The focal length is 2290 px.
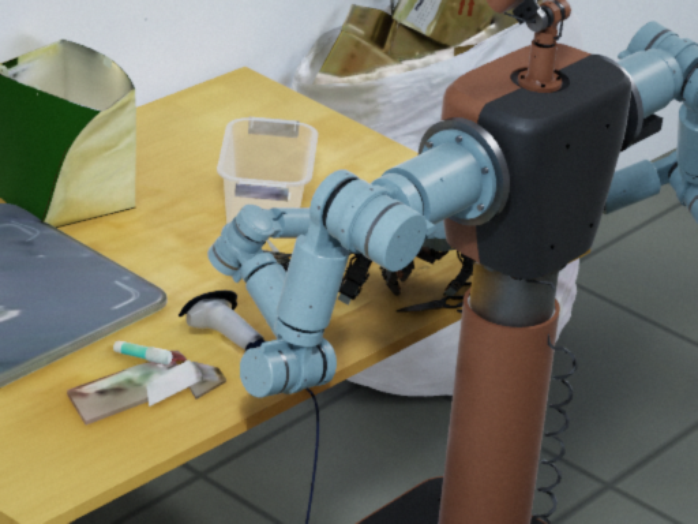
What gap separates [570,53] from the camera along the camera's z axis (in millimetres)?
3586

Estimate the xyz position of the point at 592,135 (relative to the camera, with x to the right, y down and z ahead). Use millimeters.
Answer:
(371, -192, 3488)

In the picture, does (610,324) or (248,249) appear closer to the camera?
(248,249)

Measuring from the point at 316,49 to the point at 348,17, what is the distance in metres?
0.10

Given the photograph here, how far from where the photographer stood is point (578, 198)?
11.599 feet

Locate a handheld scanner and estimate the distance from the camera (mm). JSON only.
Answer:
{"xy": [207, 314], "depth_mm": 3735}

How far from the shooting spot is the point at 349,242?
3.27 m

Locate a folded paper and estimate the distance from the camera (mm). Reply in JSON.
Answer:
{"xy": [158, 388], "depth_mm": 3618}

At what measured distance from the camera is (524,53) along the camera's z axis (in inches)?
140.83

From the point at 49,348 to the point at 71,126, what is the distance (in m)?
0.46

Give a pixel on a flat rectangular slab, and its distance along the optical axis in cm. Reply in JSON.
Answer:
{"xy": [134, 385], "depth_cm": 362.3}

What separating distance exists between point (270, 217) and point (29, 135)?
63.7 centimetres

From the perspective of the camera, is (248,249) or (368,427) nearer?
(248,249)

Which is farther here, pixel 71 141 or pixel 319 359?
pixel 71 141

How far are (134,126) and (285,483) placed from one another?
3.251ft

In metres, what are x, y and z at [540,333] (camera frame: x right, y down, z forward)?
(0.306, 0.114, 3.659)

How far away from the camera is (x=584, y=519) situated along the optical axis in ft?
15.29

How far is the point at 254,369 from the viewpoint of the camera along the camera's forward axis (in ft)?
11.13

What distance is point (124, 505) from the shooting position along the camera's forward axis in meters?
4.59

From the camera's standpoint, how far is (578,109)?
3.44 meters
